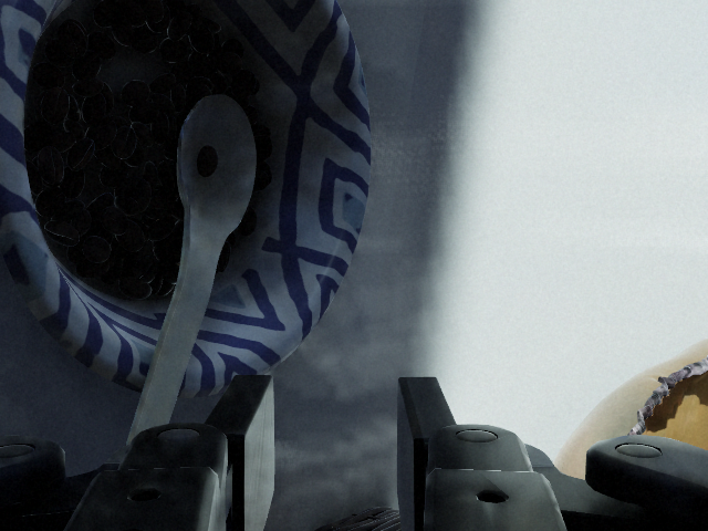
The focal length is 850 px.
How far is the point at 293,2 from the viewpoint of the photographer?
0.927 feet

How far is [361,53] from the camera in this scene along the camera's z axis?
0.362 meters

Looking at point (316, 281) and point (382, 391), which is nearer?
point (316, 281)

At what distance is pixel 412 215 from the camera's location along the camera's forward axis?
40.1cm

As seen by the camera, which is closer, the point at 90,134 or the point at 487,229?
the point at 90,134

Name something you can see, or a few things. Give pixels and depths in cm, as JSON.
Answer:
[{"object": "coffee bean", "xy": [51, 199], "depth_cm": 24.3}, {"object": "spoon", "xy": [225, 116], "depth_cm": 28.8}]

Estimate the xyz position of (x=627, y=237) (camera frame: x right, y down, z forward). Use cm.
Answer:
(20.1, -2.1, 62.4)

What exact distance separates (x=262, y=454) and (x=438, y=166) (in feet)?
0.981

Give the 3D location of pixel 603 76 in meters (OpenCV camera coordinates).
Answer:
(0.167, -0.126, 0.568)

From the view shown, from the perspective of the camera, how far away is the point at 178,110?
10.91 inches

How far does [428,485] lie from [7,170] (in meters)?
0.154

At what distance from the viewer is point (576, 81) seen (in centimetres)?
53.6

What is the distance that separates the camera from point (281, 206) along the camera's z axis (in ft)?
1.015

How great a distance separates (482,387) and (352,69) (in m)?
0.228

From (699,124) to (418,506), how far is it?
711 mm

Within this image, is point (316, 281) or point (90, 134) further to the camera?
point (316, 281)

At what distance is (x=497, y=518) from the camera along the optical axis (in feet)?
0.231

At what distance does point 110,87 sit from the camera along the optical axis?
26.2 cm
